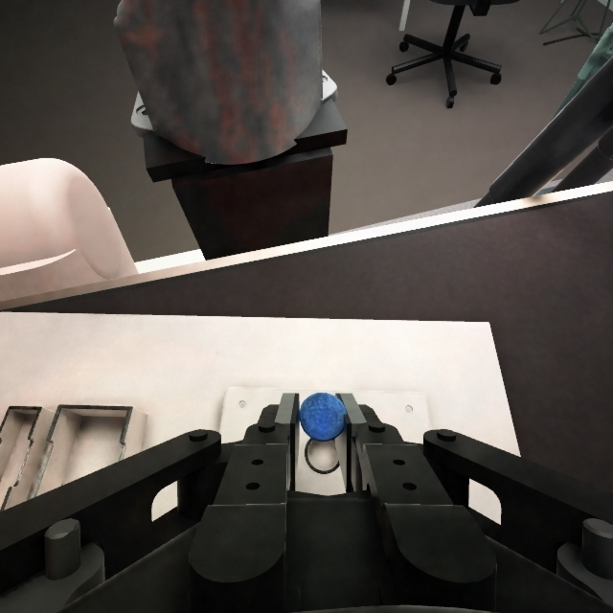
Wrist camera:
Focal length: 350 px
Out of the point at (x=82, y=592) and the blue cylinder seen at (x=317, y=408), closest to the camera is the point at (x=82, y=592).
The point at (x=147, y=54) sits 0.245 m from the camera.
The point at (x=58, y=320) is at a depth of 0.229 m.
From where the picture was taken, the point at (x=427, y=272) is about 0.250 m away.
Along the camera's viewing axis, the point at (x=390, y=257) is 0.256 m out.
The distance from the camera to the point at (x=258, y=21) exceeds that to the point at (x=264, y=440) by 0.130 m.
